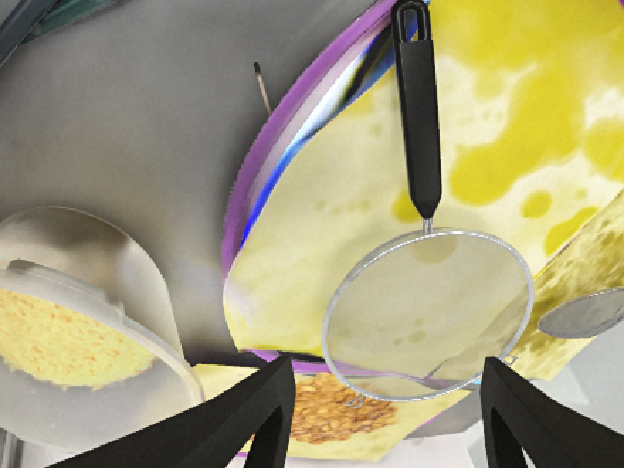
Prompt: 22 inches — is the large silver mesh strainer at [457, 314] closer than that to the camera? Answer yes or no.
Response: yes

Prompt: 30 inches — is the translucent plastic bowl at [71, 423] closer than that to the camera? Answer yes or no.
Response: yes

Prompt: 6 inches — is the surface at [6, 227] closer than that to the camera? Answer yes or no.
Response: no

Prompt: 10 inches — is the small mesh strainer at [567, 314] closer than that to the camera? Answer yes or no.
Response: no

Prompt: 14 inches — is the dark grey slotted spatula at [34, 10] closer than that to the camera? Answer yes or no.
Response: yes

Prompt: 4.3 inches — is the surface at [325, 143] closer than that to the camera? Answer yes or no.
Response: no

